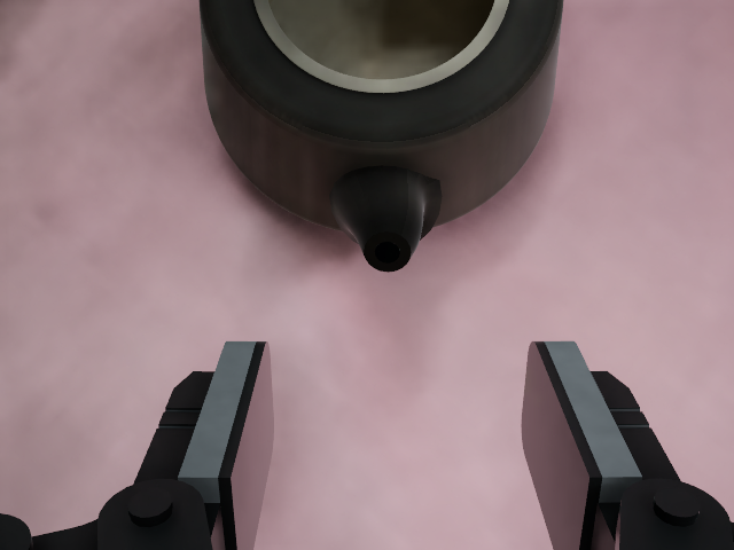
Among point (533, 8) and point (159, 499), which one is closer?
point (159, 499)

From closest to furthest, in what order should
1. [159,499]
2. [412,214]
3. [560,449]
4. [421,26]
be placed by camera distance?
[159,499]
[560,449]
[412,214]
[421,26]

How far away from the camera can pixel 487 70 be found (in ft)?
0.593

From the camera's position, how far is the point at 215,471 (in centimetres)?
10.1

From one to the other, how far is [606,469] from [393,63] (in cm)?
16.3

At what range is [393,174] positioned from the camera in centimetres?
18.3

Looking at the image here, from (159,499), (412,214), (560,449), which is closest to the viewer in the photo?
(159,499)

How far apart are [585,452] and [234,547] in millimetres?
47

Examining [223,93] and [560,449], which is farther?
[223,93]

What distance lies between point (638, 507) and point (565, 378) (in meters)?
0.029

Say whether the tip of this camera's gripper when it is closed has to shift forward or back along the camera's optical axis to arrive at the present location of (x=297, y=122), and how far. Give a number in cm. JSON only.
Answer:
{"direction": "forward", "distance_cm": 4.5}

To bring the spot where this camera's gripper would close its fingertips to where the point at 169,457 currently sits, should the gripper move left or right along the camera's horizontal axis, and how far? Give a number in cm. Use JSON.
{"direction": "left", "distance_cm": 3.2}

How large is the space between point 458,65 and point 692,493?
0.113 metres

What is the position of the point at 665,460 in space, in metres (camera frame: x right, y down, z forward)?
(0.041, 0.025, 0.109)

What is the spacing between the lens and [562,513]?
0.113m

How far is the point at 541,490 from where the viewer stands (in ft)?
0.414

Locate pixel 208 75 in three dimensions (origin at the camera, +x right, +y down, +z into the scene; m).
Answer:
(-0.040, -0.051, 0.204)

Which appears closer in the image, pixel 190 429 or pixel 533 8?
pixel 190 429

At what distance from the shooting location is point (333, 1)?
0.790ft

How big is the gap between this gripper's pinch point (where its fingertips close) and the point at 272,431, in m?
0.023

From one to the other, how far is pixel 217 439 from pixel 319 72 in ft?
0.327

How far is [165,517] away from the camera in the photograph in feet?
0.300

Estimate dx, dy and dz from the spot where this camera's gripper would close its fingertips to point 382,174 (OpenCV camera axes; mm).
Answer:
(-2, -44, 48)

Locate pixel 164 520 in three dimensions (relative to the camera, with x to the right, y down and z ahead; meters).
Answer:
(-0.023, 0.028, 0.091)

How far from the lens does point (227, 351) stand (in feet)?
0.419

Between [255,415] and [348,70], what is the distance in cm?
14.3

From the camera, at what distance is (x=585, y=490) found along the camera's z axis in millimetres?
102
